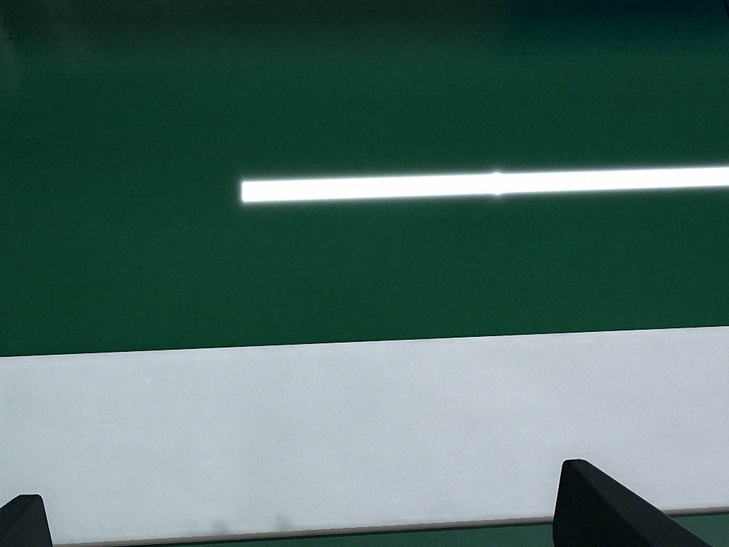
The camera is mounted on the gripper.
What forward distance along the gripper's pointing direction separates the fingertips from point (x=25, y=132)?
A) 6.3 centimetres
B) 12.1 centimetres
B
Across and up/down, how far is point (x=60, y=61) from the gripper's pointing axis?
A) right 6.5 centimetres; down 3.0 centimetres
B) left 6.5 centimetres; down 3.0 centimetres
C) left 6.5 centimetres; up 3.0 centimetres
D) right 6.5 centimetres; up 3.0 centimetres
C
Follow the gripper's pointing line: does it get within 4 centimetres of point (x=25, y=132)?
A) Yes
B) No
B
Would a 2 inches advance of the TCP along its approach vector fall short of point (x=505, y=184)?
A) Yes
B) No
A
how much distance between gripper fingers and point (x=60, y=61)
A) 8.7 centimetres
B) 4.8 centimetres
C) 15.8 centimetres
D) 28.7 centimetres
C
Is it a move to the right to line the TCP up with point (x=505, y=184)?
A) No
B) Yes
B
